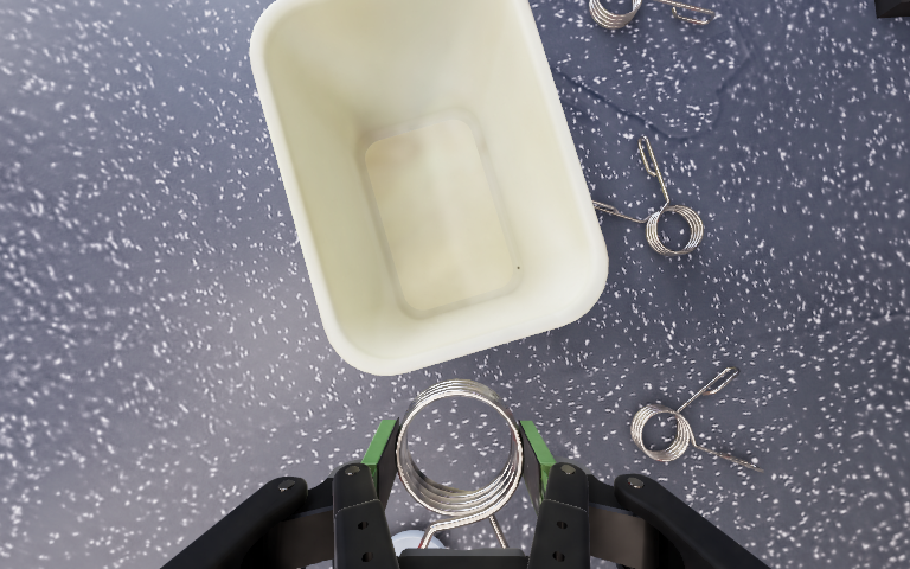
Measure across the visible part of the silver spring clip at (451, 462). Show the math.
True size ≈ 5.7 cm
Opposite edges: (394, 462), (523, 462)
Apparent size = 523 − 394 = 129 px
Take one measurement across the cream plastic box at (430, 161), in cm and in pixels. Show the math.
True size ≈ 19.8 cm
Opposite edges: (288, 201), (567, 123)
Apparent size = √((567 − 288)² + (201 − 123)²) = 290 px
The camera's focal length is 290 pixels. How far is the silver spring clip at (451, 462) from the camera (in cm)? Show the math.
Distance = focal length × true size / apparent size = 290 × 5.7 / 129 = 12.8 cm
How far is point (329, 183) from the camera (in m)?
0.25
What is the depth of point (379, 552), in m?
0.06
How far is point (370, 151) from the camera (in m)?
0.35
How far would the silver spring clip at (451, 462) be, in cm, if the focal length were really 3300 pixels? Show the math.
Distance = focal length × true size / apparent size = 3300 × 5.7 / 129 = 145.8 cm
